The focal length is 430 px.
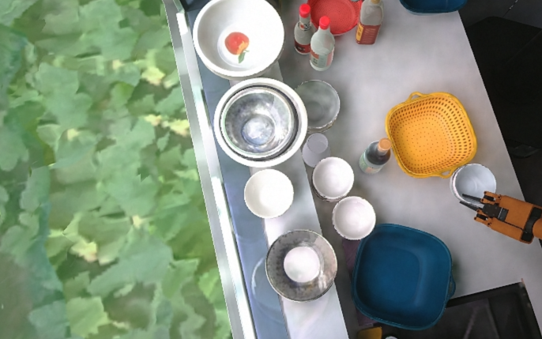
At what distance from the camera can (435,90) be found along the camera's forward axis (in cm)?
130.8

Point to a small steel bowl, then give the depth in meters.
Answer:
[254,125], 1.115 meters

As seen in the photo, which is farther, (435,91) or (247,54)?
(435,91)

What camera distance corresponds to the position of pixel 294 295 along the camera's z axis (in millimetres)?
1019

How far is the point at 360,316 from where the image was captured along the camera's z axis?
3.932 feet

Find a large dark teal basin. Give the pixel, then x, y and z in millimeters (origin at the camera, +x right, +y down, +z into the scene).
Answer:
(400, 297), at (362, 358, 1198)

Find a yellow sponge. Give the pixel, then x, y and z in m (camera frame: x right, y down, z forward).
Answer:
(366,337), at (0.259, 0.456, 1.168)

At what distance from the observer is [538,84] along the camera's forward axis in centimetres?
144.7

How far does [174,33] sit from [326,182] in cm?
59.1

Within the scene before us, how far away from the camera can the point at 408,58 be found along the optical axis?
133.3cm

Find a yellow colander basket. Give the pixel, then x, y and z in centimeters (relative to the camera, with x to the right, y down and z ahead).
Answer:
(437,124), at (50.0, -13.5, 128.6)

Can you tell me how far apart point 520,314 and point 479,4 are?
3.703ft

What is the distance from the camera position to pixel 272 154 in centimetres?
103.3

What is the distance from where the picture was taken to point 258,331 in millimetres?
1035

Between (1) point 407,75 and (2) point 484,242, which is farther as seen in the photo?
(1) point 407,75

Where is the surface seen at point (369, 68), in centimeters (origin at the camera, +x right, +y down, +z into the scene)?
(30.6, -31.4, 133.6)

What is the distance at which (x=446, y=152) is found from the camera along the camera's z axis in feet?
4.16

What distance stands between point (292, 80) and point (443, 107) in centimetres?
45.9

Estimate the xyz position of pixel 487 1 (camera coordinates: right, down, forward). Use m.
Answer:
(0.822, -0.637, 1.623)

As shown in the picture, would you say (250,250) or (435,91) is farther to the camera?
(435,91)

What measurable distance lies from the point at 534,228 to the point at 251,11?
33.15 inches

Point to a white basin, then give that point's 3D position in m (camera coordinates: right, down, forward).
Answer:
[236,31], at (-0.091, -0.369, 1.158)
